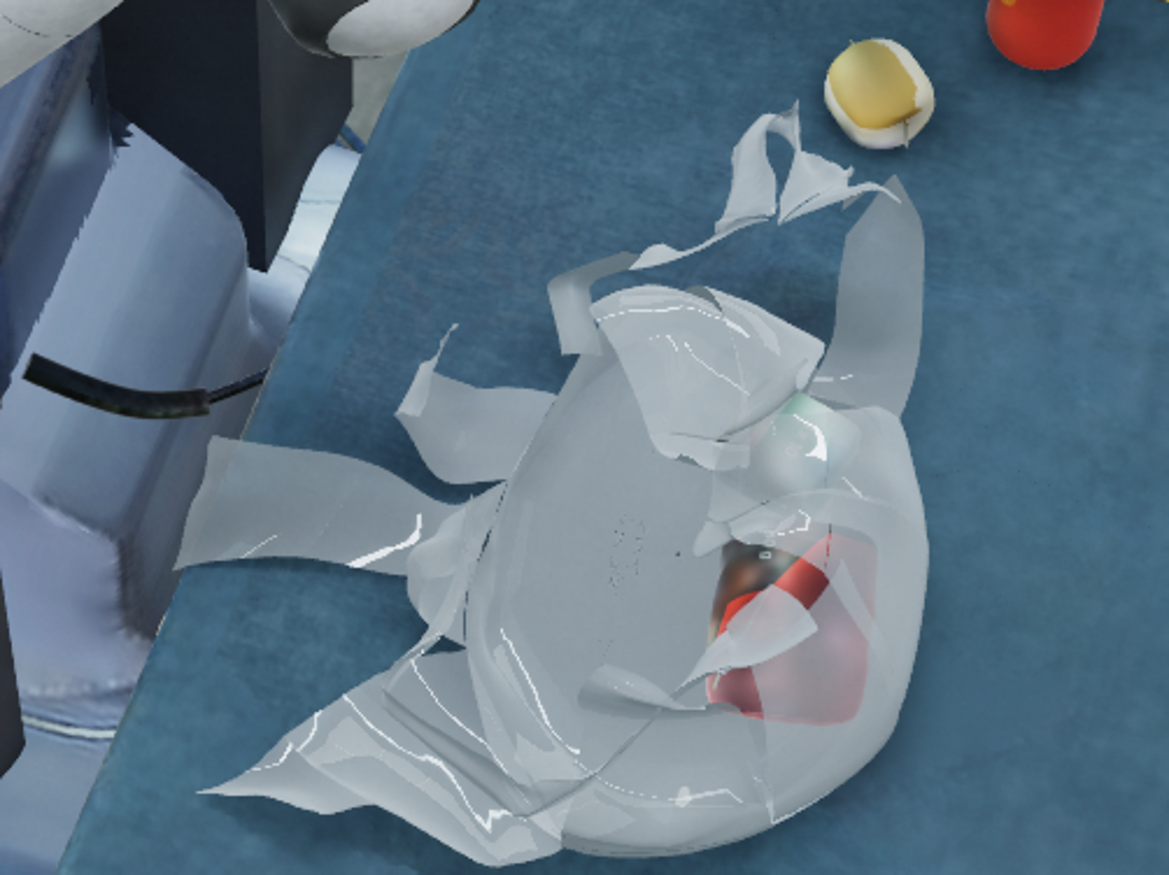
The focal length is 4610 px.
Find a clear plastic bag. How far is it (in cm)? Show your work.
Position in the image: (499, 736)
Edges: (215, 793), (910, 388)
Apparent size = sqrt((910 - 215)^2 + (793 - 388)^2) = 804 px
Actual size: about 41.9 cm
Distance from the camera = focal length * actual size / apparent size = 4610 * 41.9 / 804 = 240.2 cm
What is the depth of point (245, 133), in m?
2.793
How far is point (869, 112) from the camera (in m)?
2.524
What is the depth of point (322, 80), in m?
2.886
